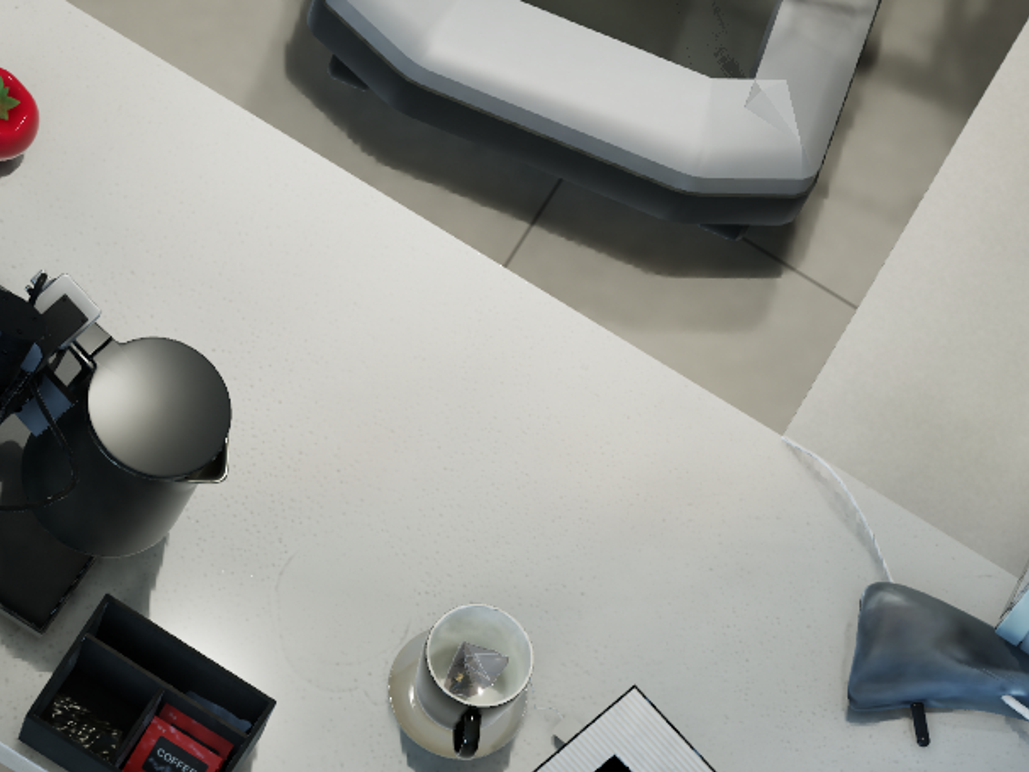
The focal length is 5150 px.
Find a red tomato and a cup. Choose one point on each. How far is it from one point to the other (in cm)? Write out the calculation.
Red tomato: pixel (0, 123), depth ≈ 423.7 cm
Cup: pixel (455, 632), depth ≈ 418.5 cm
Offset in the image plane ≈ 56.3 cm
Depth offset = 423.7 − 418.5 = 5.2 cm
Distance = √(offset in the image plane² + depth offset²) = √(56.3² + 5.2²) = 56.5 cm
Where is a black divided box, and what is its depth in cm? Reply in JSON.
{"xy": [148, 662], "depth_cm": 414.7}
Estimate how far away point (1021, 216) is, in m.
4.502
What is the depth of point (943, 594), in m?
4.358
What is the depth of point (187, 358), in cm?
400.9
